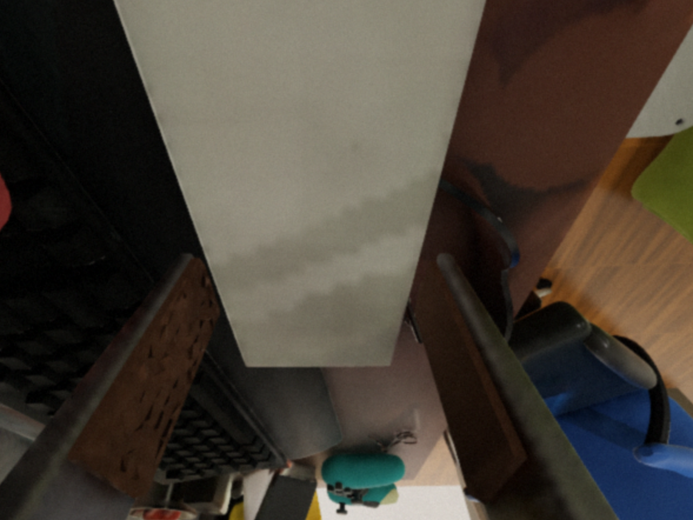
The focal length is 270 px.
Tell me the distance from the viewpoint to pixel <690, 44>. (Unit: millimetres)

393 mm

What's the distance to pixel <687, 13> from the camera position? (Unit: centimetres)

9.3 cm

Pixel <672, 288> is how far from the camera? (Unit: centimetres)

135.7 cm

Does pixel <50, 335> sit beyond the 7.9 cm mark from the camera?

Yep

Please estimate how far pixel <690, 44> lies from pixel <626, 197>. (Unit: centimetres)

78.7 cm

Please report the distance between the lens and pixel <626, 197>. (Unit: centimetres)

100.4 cm

